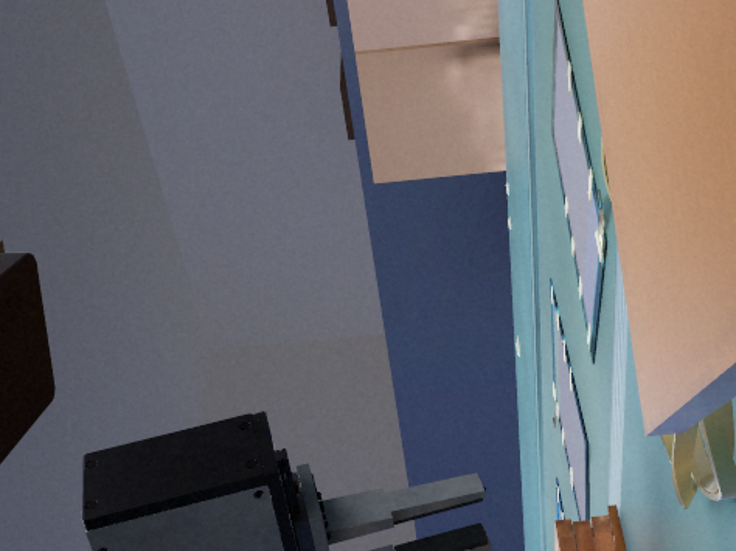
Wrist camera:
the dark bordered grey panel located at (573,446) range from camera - 940 mm
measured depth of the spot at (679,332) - 131 mm
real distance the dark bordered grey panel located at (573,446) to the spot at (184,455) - 528 mm
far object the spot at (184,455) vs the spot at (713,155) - The spot at (184,455)
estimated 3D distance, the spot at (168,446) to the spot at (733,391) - 393 mm
